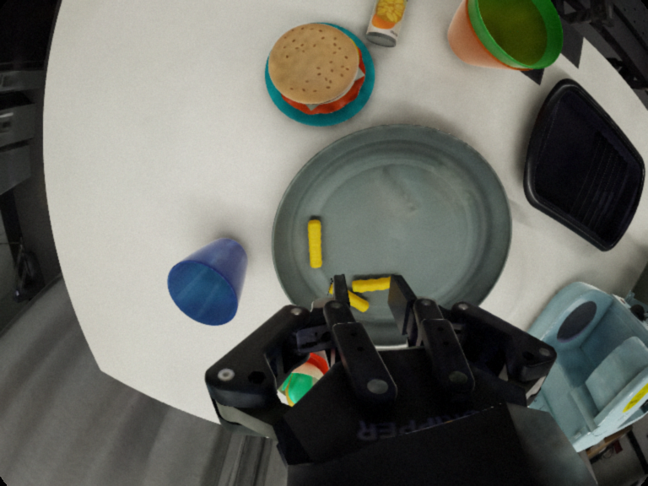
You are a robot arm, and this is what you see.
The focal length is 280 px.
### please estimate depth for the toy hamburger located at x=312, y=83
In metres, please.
Around 0.170m

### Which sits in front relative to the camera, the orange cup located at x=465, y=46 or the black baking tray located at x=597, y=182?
The orange cup

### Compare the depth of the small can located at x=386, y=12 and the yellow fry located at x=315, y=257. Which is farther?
The yellow fry

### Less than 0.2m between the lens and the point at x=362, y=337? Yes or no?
Yes

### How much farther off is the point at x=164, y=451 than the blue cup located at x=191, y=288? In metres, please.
Around 0.397m

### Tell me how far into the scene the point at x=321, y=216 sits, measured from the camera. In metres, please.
Around 0.280m

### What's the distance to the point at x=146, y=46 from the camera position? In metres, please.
Around 0.207m

